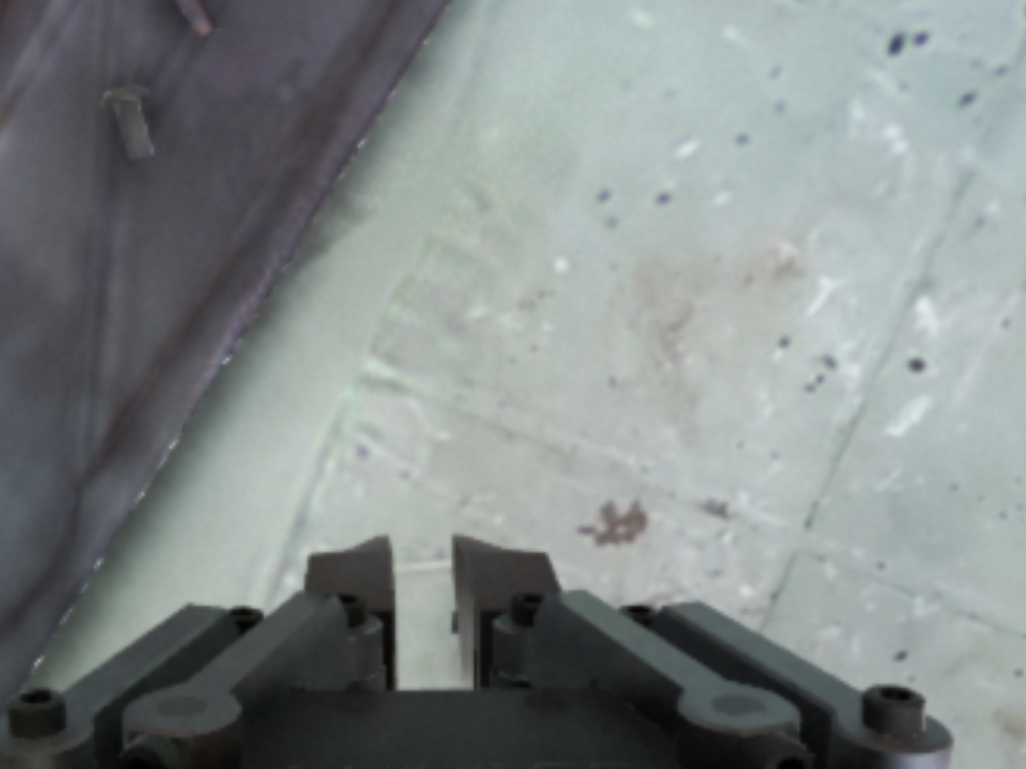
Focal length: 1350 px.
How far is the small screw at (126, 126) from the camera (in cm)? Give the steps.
Physical span ~ 1.3 cm
Edge pixels: (123, 88), (130, 159)
Span in pixels = sqrt((130 - 123)**2 + (159 - 88)**2) = 71 px
Distance = focal length * physical span / span in pixels = 1350 * 1.3 / 71 = 24.7 cm
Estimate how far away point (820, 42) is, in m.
0.255
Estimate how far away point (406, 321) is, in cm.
26.4
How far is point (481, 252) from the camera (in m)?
0.262
